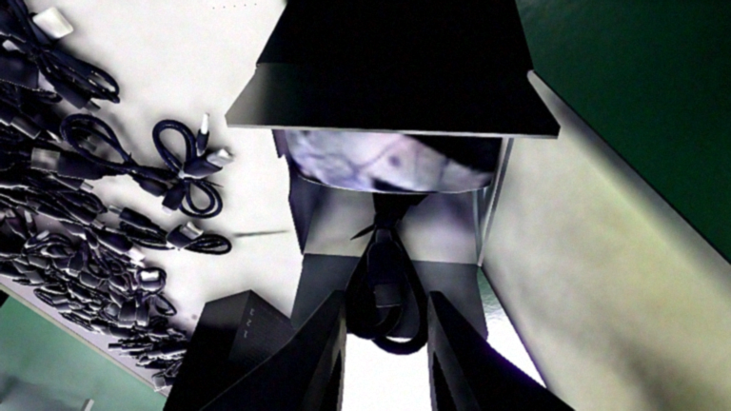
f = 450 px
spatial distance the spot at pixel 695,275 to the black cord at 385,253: 76 mm
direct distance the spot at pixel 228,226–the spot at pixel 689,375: 292 mm
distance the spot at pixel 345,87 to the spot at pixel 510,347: 393 mm
